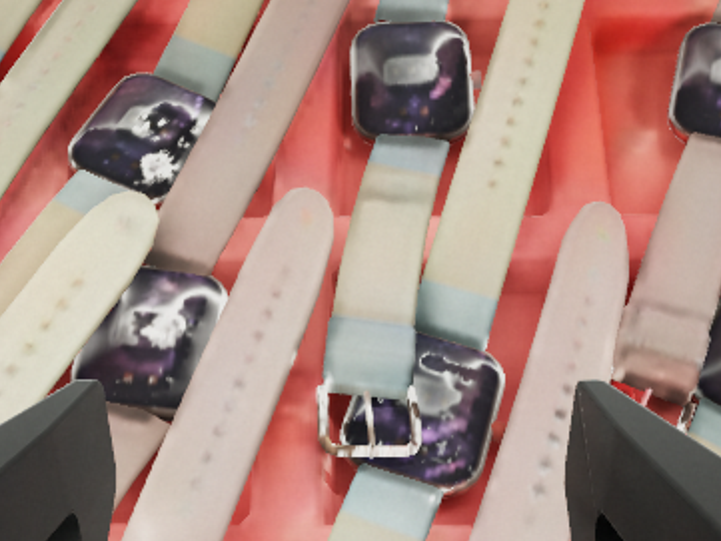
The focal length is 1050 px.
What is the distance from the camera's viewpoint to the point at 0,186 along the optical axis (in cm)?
28.0

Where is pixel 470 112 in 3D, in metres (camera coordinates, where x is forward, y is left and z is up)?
(0.300, -0.031, 0.045)

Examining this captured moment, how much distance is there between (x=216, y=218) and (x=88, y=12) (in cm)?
8.0

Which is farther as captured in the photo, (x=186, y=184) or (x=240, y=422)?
(x=186, y=184)

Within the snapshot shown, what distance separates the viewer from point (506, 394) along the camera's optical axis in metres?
0.268

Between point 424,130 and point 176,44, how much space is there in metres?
0.079

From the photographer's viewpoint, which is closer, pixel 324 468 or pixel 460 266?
pixel 324 468

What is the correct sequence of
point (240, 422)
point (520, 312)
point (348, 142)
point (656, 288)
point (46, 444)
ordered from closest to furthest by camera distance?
point (46, 444)
point (240, 422)
point (656, 288)
point (520, 312)
point (348, 142)

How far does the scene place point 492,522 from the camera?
226mm

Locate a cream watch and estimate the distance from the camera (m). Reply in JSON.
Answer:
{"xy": [518, 80], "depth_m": 0.289}

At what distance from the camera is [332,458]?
0.842 feet

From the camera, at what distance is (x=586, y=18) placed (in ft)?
1.037

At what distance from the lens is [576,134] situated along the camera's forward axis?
293 mm

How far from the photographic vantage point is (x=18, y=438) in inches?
3.49

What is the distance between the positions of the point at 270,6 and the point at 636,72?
113 millimetres

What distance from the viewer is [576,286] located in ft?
0.836

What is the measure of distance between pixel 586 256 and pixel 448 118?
0.063 metres

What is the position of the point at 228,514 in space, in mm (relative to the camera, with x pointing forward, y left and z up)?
(230, 29, -54)
